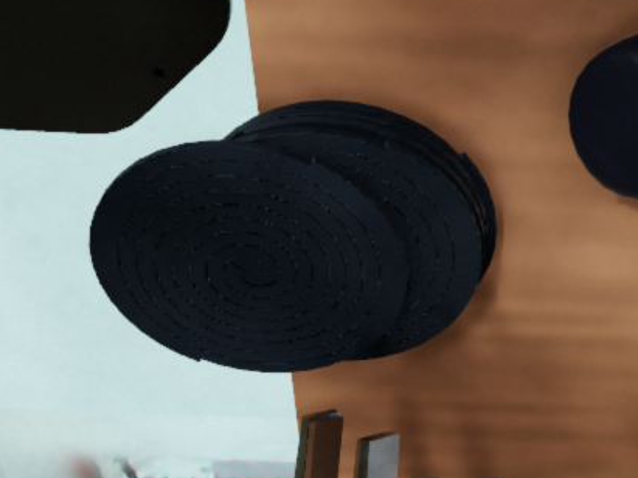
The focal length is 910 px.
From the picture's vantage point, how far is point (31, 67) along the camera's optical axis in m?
0.856

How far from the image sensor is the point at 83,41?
83.1 centimetres

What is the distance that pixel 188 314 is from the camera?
1.226 ft

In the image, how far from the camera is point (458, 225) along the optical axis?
0.332 meters

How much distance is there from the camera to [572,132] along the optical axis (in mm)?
304

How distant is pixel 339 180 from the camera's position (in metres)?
0.320

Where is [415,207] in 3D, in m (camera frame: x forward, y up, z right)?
(0.329, 0.012, 0.035)

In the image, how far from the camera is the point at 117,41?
826 millimetres

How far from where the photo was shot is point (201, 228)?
34.3 cm
